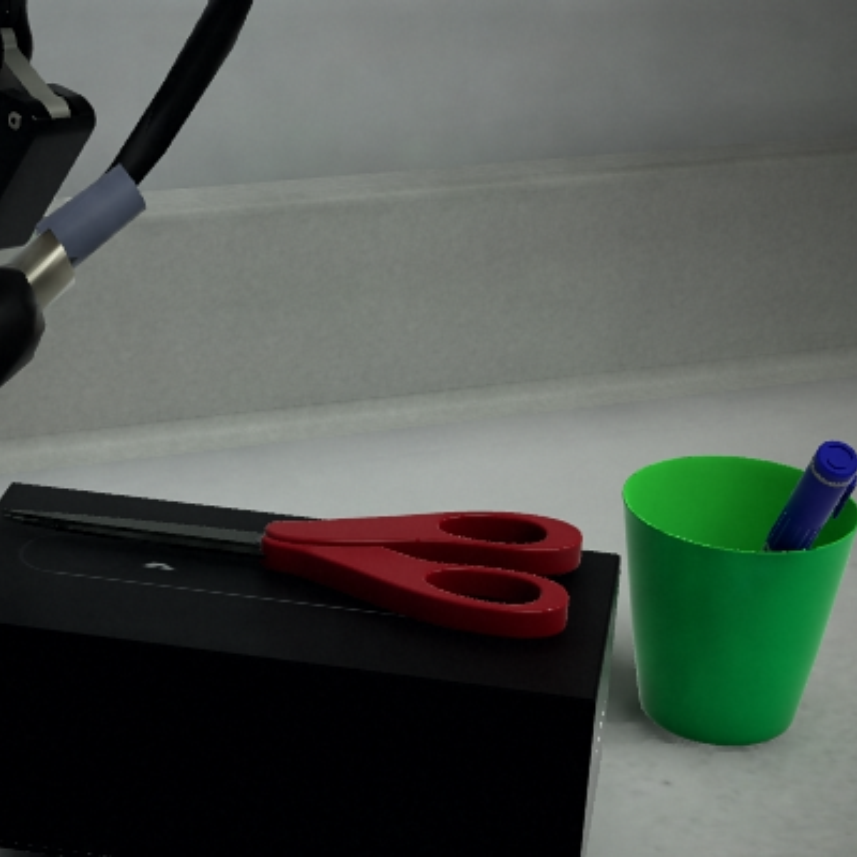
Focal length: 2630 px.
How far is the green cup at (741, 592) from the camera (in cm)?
91.0
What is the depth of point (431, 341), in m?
1.12
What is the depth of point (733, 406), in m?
1.16
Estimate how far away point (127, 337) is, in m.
1.07
